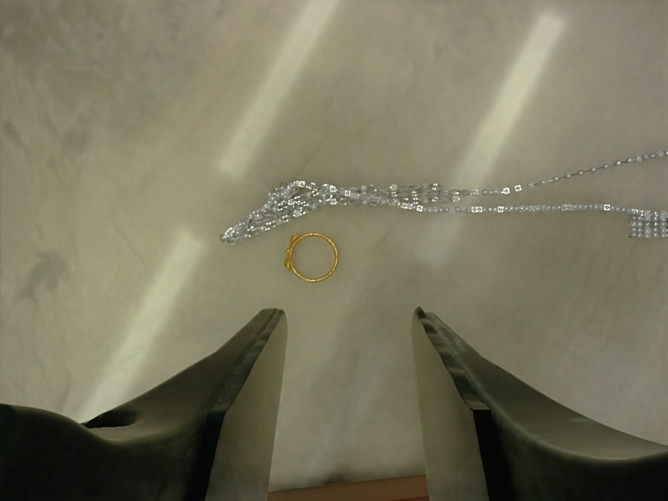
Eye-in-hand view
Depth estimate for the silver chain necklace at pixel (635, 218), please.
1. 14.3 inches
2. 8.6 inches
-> 2. 8.6 inches
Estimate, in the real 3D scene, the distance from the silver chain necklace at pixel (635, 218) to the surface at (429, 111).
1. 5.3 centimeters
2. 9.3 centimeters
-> 2. 9.3 centimeters
